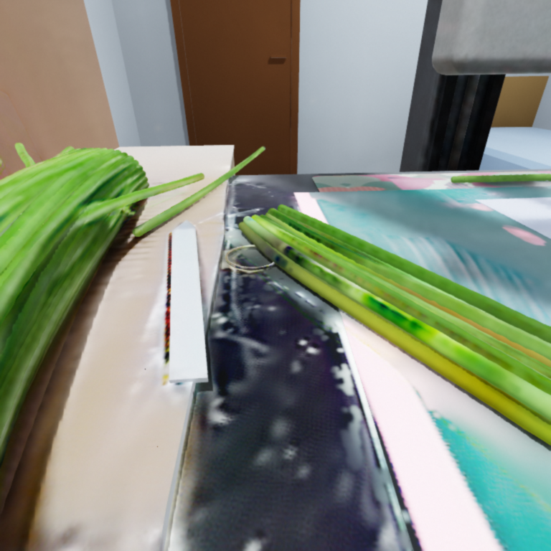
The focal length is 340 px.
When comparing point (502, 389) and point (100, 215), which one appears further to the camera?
point (100, 215)

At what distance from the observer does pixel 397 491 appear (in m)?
0.082

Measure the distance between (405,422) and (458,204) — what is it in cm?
22.4

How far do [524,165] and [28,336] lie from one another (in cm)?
214.9

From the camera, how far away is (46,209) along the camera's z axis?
5.32 inches

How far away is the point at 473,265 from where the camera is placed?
7.07 inches

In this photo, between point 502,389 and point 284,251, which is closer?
point 502,389

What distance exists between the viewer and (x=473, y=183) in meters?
0.324

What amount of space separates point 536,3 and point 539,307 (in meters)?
0.402

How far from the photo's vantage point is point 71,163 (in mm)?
187

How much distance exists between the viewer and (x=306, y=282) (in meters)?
0.161

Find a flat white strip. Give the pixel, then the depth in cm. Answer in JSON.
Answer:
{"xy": [189, 354], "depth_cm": 11.7}

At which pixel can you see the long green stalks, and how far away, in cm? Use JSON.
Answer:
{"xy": [493, 324], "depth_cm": 11.6}

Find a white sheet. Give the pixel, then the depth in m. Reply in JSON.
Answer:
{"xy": [540, 221], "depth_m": 0.233}

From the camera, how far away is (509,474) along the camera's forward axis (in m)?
0.085

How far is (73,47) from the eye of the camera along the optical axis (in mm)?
398

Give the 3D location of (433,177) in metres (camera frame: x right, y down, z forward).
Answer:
(0.162, -0.100, 0.345)

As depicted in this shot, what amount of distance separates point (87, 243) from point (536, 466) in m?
0.176

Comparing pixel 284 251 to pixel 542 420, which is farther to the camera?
pixel 284 251

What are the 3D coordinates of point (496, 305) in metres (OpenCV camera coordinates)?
(0.080, 0.011, 0.122)
